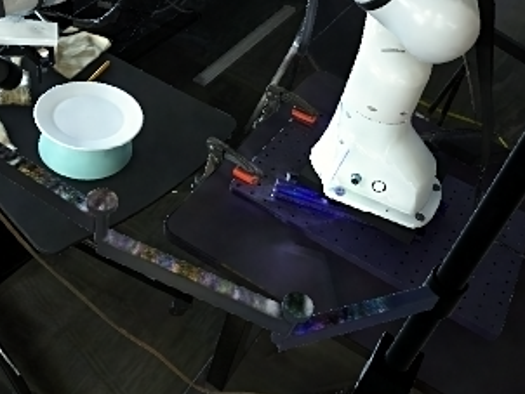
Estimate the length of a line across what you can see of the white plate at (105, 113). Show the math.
Real span ≈ 18.8 cm
Edges: (34, 116), (142, 116)
Span in pixels = 142 − 34 = 108 px
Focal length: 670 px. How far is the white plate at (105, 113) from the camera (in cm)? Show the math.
Distance = focal length × real span / span in pixels = 670 × 18.8 / 108 = 116.6 cm
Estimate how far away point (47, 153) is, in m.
1.195
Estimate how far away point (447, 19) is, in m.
0.805
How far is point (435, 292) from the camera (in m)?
0.772
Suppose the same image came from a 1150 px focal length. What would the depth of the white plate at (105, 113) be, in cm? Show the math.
Distance = focal length × real span / span in pixels = 1150 × 18.8 / 108 = 200.2 cm
